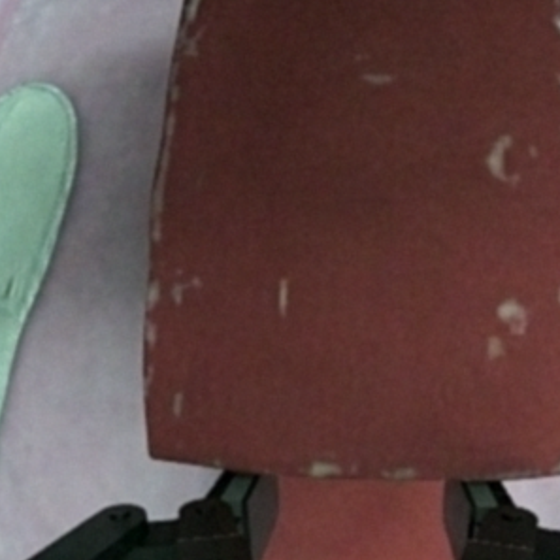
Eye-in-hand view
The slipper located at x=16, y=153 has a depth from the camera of 325 millimeters.
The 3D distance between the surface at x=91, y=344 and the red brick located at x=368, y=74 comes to 242 millimeters.
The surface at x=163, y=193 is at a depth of 138 millimeters.
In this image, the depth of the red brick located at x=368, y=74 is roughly 133 millimeters.
